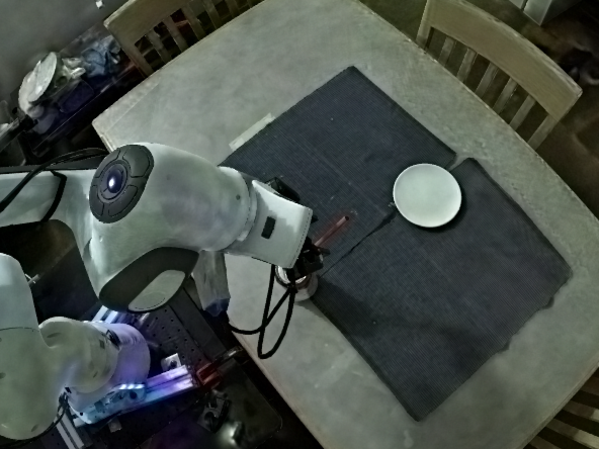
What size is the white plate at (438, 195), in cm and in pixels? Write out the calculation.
True size ≈ 13.8 cm
Edges: (393, 195), (461, 195)
Size in the image = 461 − 393 = 68 px
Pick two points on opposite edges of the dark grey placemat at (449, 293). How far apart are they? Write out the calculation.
True size ≈ 32.7 cm
Edges: (389, 223), (499, 350)
Size in the image = √((499 − 389)² + (350 − 223)²) = 168 px
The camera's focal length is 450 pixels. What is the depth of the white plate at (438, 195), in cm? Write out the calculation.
Distance from the camera = focal length × true size / size in the image = 450 × 13.8 / 68 = 91.3 cm
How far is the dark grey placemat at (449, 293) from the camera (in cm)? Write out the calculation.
Distance from the camera = focal length × true size / size in the image = 450 × 32.7 / 168 = 87.6 cm
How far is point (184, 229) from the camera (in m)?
0.367
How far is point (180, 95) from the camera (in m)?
0.992
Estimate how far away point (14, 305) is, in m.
0.471
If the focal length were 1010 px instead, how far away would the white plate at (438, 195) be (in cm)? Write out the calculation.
Distance from the camera = focal length × true size / size in the image = 1010 × 13.8 / 68 = 205.0 cm
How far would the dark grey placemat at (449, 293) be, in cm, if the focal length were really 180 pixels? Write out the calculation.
Distance from the camera = focal length × true size / size in the image = 180 × 32.7 / 168 = 35.0 cm
